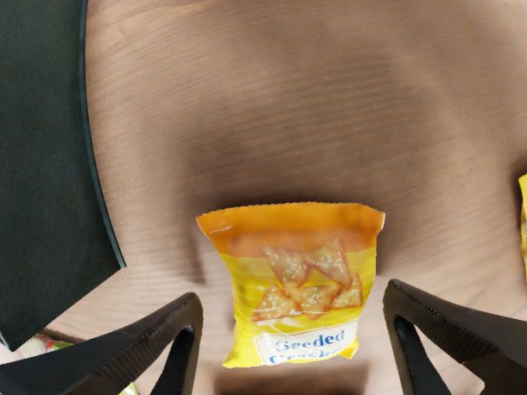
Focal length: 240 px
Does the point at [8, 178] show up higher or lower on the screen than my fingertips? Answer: higher
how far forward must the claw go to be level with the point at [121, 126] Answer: approx. 2.7 centimeters
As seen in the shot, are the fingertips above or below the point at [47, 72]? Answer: below
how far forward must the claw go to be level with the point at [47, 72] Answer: approx. 0.6 centimeters
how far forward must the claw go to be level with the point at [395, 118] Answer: approx. 2.6 centimeters
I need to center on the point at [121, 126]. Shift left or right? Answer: left
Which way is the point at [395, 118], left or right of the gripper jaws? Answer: right
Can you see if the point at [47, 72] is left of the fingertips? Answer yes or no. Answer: yes
